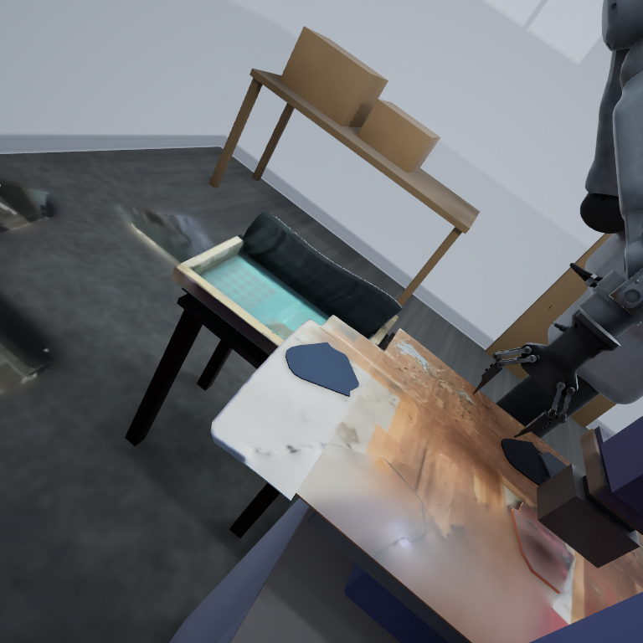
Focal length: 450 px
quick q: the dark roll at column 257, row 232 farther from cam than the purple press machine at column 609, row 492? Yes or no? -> Yes.
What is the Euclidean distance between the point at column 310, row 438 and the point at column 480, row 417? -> 402 millimeters.
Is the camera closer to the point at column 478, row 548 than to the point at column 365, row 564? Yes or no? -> No.
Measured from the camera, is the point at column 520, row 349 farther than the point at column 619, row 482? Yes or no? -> Yes.
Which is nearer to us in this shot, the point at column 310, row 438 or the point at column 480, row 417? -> The point at column 310, row 438.
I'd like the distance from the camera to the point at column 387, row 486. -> 575 millimeters.
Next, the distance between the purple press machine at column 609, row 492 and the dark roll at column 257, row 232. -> 978 millimeters.
